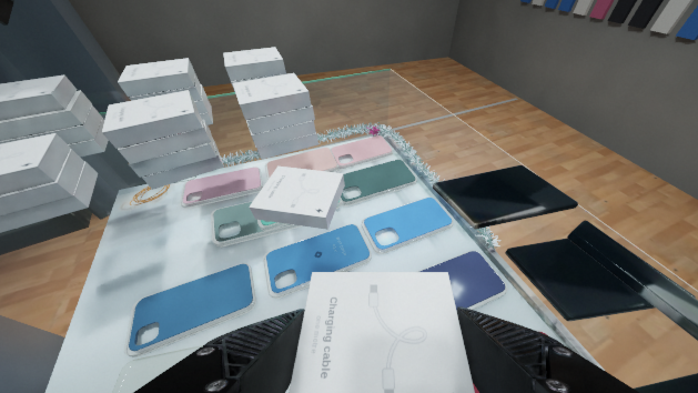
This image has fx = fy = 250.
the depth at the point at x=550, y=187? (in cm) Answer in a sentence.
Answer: From where the picture was taken, the point at x=550, y=187 is about 24.5 centimeters away.
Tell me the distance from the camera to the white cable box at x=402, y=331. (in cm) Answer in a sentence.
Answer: The camera is separated from the white cable box at x=402, y=331 by 11.9 centimeters.
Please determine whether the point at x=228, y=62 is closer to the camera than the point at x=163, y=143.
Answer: no
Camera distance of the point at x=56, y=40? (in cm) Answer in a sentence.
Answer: The point at x=56, y=40 sits 130.6 centimeters from the camera.
